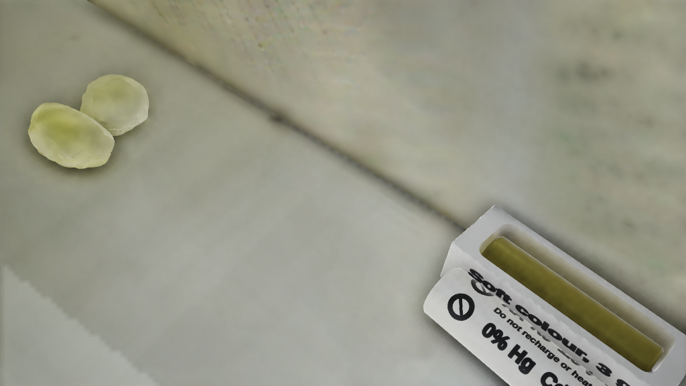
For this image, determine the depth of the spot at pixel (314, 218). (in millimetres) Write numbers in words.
two hundred twenty-six millimetres
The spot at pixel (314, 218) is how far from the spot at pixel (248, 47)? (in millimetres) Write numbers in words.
fifty-seven millimetres
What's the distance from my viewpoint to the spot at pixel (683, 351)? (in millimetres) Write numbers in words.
one hundred ninety-three millimetres
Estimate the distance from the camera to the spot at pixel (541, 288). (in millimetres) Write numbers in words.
two hundred three millimetres
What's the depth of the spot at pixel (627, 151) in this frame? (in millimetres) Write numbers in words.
one hundred eighty-six millimetres
